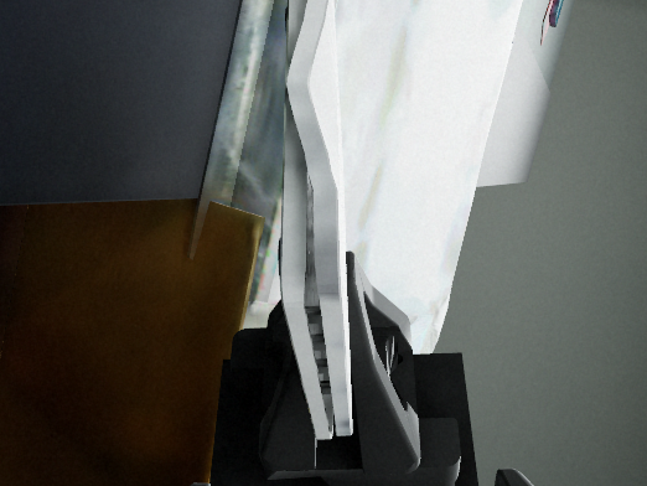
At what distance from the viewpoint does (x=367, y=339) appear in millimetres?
266

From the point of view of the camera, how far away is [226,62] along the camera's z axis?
0.485 meters

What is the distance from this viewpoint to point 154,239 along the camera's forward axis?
0.522 m

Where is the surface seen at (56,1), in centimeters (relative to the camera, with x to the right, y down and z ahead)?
(-10.5, -9.5, 32.9)

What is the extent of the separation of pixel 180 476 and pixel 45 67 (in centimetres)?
27.4

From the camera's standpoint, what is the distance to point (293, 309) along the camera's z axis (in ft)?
0.577

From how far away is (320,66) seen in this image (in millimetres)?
200

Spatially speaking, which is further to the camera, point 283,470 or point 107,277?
point 107,277

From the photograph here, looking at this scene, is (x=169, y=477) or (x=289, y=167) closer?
(x=289, y=167)

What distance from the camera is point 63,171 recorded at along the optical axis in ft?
1.193

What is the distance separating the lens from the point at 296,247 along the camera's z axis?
175mm

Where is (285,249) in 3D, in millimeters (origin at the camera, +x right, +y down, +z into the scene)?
(-8, 1, 175)

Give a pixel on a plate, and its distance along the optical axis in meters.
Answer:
(315, 113), 0.187 meters

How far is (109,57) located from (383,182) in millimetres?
237

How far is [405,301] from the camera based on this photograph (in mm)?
591

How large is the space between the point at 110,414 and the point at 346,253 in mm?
327

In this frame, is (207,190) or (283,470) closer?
(283,470)

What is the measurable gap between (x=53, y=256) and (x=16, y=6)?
0.282m
